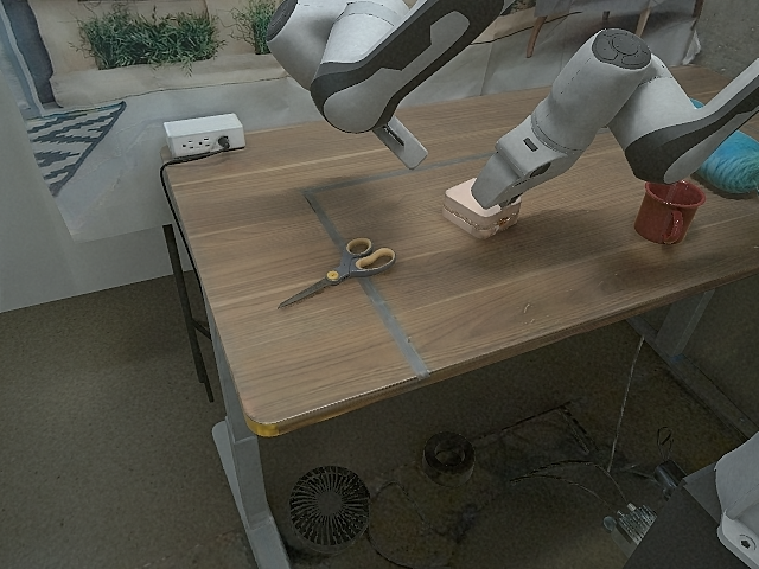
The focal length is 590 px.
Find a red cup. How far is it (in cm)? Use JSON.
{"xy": [668, 208], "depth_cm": 92.9}
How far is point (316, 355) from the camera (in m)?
0.750
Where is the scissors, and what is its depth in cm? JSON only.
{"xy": [349, 264], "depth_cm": 86.9}
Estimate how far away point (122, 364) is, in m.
1.866
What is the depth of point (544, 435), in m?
1.725
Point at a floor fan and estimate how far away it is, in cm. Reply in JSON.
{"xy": [338, 522], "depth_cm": 140.9}
